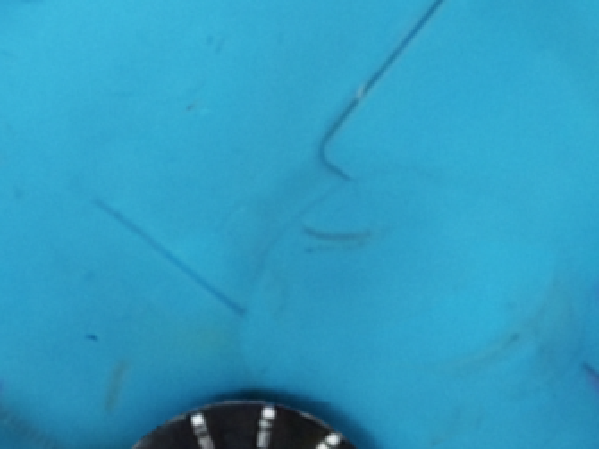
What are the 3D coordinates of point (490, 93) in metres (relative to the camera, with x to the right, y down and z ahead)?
(0.021, -0.014, 0.152)

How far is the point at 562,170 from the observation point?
155 mm

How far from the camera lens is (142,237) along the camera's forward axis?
0.503ft

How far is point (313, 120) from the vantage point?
0.498 feet

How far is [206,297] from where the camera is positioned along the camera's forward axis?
156 mm

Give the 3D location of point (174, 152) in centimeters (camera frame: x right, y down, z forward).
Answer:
(-1.4, -0.8, 15.2)

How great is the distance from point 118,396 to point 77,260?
0.055ft

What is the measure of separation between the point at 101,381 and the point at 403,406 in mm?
35

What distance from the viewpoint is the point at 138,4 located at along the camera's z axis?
0.147 metres

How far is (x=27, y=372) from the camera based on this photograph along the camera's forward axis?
15.6 centimetres

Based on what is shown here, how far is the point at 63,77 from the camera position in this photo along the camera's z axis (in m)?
0.148

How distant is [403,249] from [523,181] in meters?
0.015

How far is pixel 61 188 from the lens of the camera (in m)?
0.151

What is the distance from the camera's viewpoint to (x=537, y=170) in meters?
0.155

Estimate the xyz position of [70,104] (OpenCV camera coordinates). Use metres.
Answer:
(-0.025, -0.013, 0.149)
